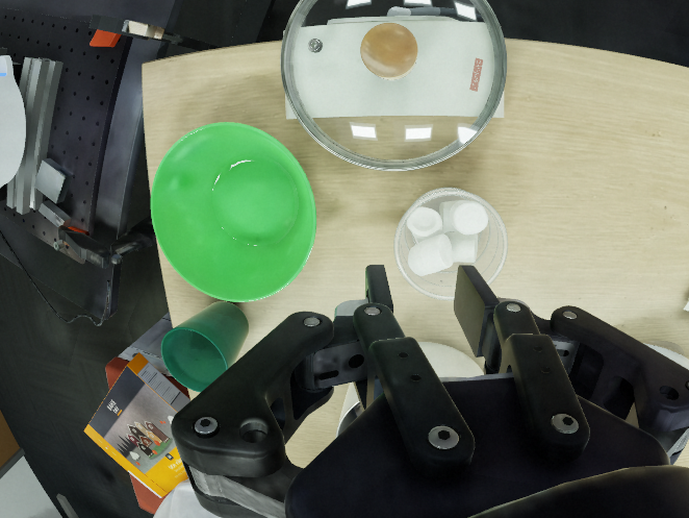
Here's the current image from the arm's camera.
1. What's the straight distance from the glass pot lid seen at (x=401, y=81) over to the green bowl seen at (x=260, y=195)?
approximately 187 mm
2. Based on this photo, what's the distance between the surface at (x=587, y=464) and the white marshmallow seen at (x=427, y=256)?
approximately 272 mm
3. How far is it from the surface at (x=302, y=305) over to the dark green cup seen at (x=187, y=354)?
approximately 136 mm
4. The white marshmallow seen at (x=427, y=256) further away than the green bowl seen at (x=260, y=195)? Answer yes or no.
no
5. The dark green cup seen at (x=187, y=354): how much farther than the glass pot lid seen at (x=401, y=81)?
approximately 152 mm
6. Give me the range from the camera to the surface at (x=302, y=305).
approximately 431 mm
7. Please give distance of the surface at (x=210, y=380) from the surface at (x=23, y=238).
approximately 405 mm
